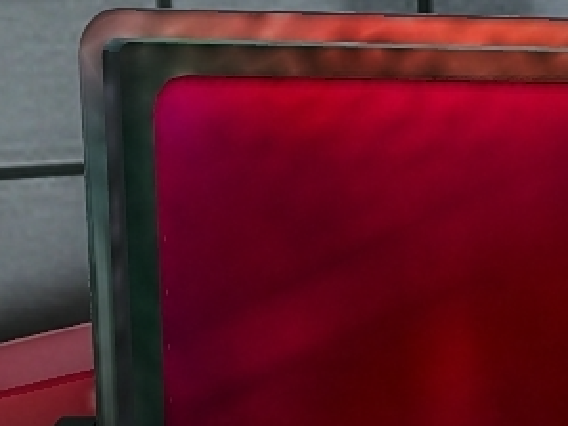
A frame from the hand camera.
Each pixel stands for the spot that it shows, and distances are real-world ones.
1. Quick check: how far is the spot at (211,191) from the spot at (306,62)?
~20 millimetres
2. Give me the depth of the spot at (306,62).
~111 millimetres
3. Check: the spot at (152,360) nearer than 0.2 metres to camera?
Yes
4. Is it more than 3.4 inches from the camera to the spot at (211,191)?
Yes
